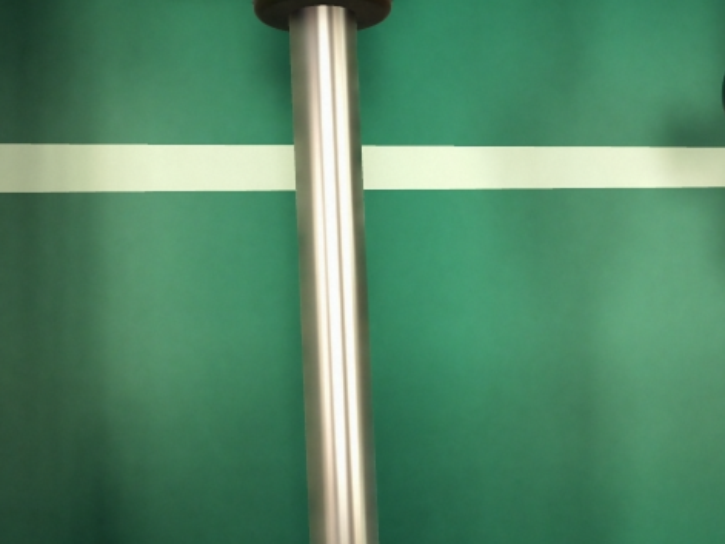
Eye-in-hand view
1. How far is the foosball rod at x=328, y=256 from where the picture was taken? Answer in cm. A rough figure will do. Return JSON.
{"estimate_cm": 22}
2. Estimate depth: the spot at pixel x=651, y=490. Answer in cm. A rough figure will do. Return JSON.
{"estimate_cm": 33}
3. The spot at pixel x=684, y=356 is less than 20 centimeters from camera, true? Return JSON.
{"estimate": false}
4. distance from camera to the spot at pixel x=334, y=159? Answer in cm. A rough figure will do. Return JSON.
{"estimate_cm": 22}
